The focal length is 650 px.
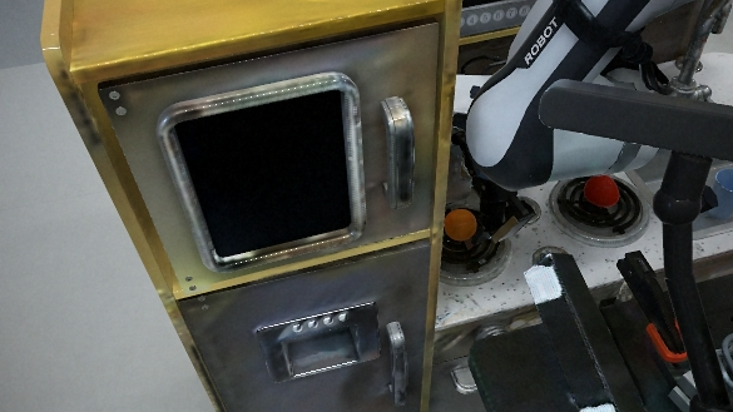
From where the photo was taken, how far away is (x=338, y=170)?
557 mm

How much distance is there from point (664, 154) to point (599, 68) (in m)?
0.599

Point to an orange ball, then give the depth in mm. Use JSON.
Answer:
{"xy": [465, 229], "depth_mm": 835}

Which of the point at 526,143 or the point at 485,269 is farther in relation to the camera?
the point at 485,269

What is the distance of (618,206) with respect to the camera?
2.904 ft

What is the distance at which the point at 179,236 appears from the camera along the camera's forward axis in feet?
1.837

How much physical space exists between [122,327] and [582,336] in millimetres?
1171

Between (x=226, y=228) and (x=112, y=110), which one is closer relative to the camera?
(x=112, y=110)

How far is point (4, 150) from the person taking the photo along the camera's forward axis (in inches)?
75.19

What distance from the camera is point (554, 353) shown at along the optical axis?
0.602 meters

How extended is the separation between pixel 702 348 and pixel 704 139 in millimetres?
124

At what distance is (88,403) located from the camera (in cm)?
135.3

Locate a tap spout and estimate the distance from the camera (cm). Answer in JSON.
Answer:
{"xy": [723, 0], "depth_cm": 89.8}

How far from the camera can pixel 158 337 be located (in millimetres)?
1455

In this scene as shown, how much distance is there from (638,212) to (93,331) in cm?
119.0

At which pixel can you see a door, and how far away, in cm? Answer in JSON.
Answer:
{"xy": [227, 147], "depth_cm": 50.4}

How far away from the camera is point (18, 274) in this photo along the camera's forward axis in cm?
159.3

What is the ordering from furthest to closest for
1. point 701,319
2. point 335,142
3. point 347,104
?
point 335,142 → point 347,104 → point 701,319

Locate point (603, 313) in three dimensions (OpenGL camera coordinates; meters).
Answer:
(0.229, -0.104, -0.628)

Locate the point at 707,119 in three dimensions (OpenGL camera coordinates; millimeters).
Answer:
(183, 47, -350)

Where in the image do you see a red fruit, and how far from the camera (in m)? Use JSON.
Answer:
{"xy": [605, 188], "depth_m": 0.862}
